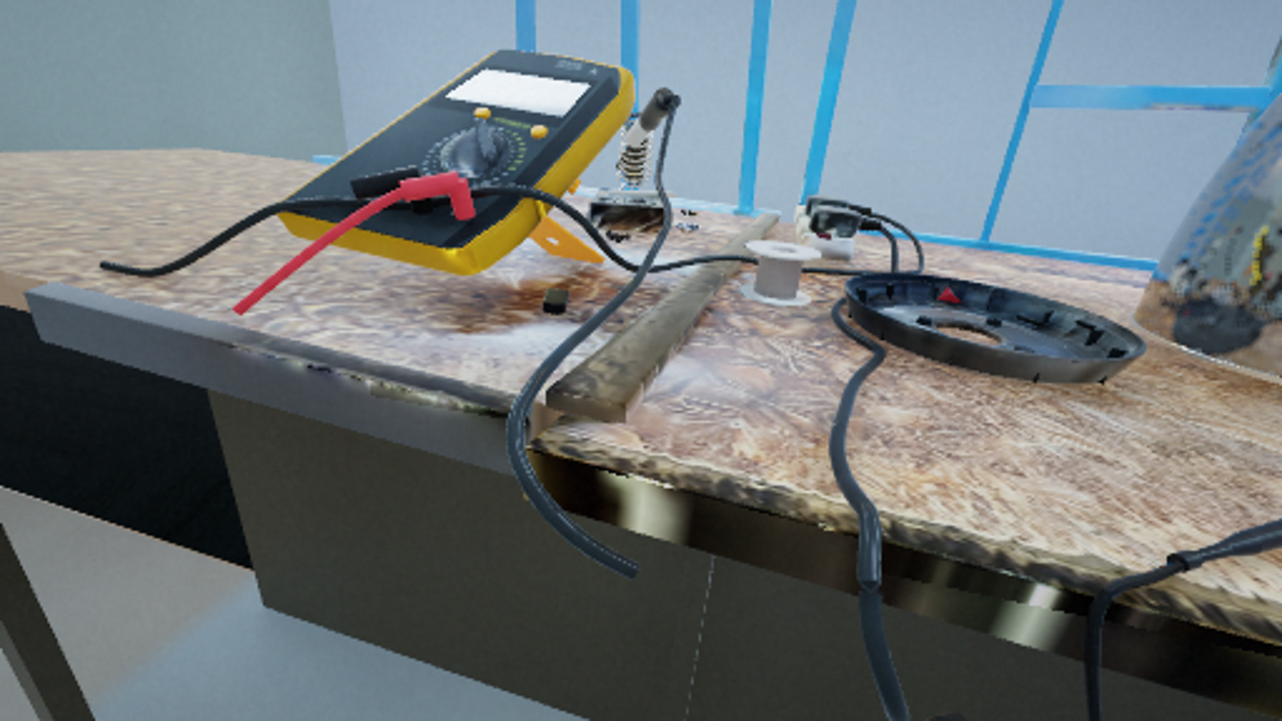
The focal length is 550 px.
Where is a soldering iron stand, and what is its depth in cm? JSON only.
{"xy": [647, 216], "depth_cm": 61.5}
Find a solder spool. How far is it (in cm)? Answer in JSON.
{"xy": [779, 271], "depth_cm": 39.6}
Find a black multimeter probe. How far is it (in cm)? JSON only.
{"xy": [1238, 547], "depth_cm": 17.2}
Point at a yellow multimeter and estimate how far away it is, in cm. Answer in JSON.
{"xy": [507, 123], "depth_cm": 35.0}
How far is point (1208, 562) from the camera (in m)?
0.169
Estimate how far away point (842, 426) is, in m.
0.216
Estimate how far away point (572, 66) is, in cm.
38.7
